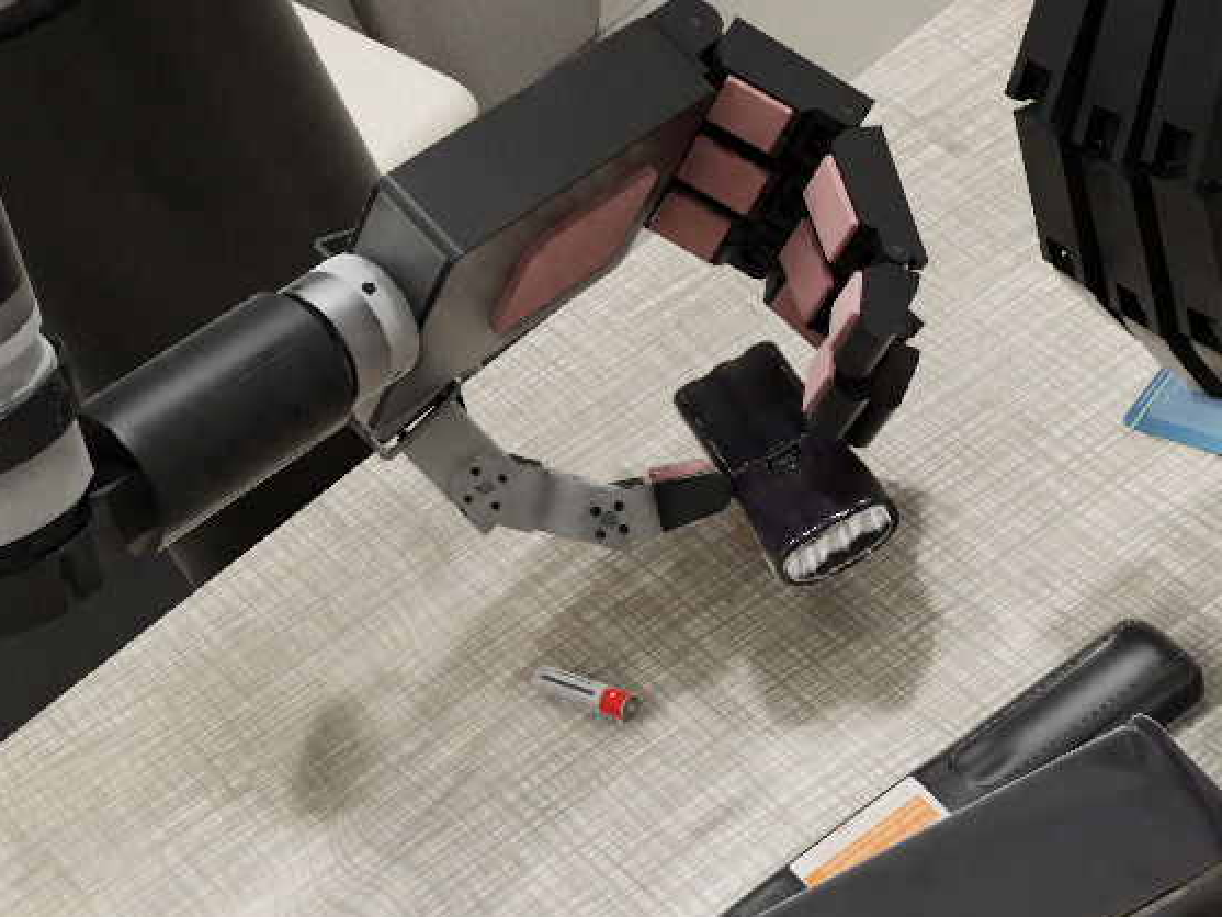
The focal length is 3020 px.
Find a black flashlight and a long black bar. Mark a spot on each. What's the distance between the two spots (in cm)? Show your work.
Black flashlight: pixel (797, 538), depth ≈ 104.4 cm
Long black bar: pixel (1122, 652), depth ≈ 102.0 cm
Difference across the image ≈ 11.4 cm
Depth difference = 104.4 - 102.0 = 2.4 cm
Distance = sqrt(difference across the image^2 + depth difference^2) = sqrt(11.4^2 + 2.4^2) = 11.6 cm
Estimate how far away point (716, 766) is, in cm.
107.9
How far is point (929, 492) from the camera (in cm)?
113.1
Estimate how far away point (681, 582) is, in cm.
114.5
